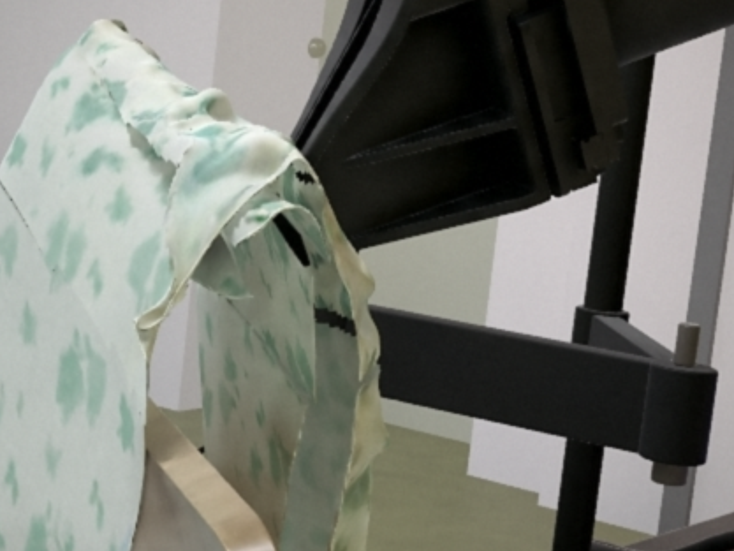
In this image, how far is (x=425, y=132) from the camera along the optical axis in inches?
21.34

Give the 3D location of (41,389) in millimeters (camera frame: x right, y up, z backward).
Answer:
(-84, -29, -515)

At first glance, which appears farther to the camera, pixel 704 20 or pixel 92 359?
pixel 704 20

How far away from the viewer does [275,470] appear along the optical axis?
533 millimetres

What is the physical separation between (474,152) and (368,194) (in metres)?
0.032

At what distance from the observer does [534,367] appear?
101.6 centimetres

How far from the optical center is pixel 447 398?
1.043 meters

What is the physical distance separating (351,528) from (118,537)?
0.072m

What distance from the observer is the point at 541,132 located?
535 mm

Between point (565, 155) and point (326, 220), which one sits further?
point (565, 155)

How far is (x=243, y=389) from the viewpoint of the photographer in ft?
1.834

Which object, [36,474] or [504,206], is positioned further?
[504,206]

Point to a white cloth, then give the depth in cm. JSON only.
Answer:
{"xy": [73, 236], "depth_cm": 52.8}

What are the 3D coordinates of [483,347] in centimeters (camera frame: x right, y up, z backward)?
(6.0, -3.7, -103.0)

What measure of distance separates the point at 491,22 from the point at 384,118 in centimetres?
4.0

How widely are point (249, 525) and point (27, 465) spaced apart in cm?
11.7

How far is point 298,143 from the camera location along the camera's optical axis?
548 mm

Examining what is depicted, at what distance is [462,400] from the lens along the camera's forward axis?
103.8cm
